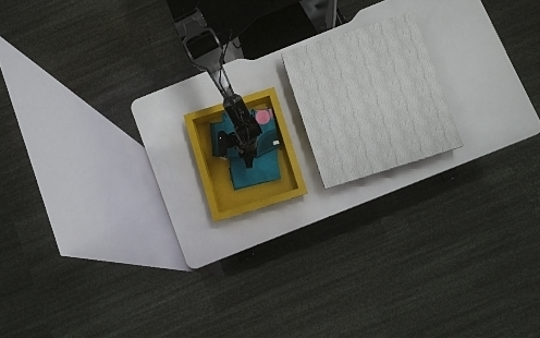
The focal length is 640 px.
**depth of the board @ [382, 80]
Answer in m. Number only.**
1.96

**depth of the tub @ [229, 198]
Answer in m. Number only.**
2.02

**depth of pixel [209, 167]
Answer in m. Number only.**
2.04

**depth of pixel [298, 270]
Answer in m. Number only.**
2.71

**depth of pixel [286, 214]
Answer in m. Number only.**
2.01

